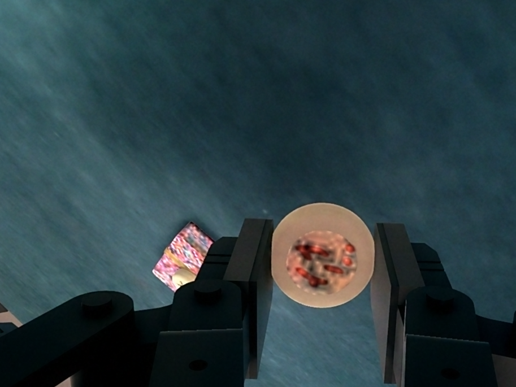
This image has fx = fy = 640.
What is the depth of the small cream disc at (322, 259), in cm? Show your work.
Real size ~ 2.6 cm
Opposite edges: (322, 202), (322, 307)
Size in the image = 307 - 202 = 105 px
Depth = focal length * real size / size in the image = 640 * 2.6 / 105 = 15.8 cm
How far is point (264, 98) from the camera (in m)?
0.34
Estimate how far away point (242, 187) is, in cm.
40.0
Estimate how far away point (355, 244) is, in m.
0.15
